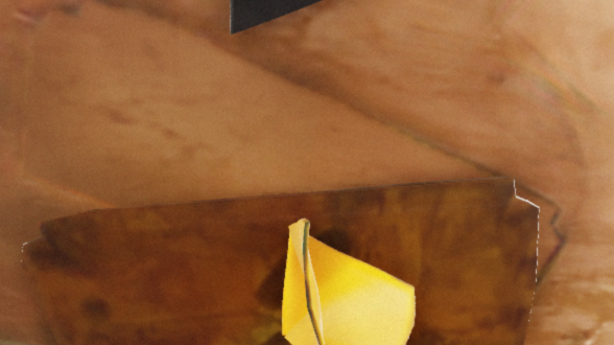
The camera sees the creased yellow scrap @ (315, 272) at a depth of 14 centimeters.
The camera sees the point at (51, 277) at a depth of 15 centimeters.
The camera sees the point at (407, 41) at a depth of 12 centimeters.
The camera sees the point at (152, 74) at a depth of 13 centimeters.
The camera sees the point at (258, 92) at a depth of 13 centimeters.
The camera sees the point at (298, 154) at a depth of 13 centimeters.
